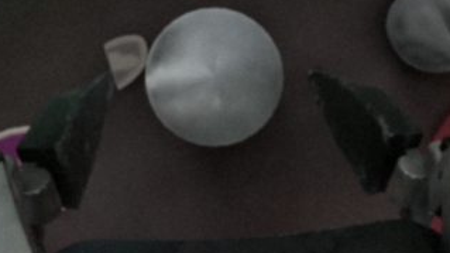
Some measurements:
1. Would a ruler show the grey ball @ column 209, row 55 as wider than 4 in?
Nope.
